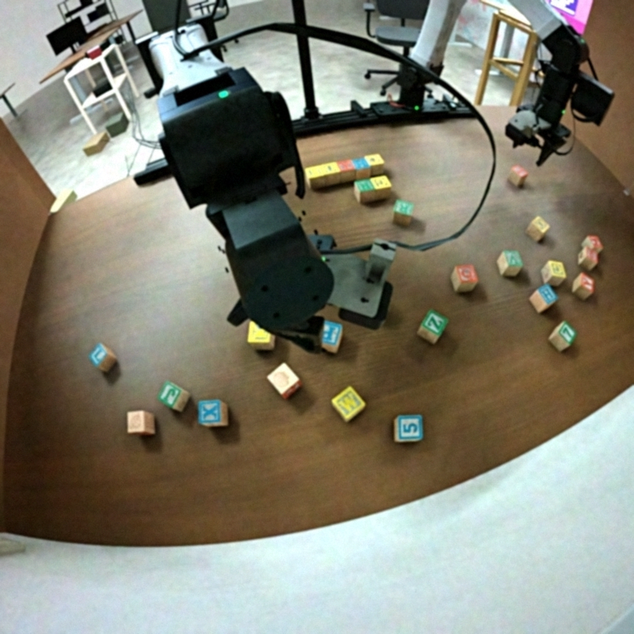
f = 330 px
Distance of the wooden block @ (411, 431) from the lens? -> around 0.364 metres
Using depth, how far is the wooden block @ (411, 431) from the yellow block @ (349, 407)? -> around 0.081 metres
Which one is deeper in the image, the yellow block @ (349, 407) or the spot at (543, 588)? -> the yellow block @ (349, 407)
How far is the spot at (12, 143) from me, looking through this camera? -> around 0.483 metres
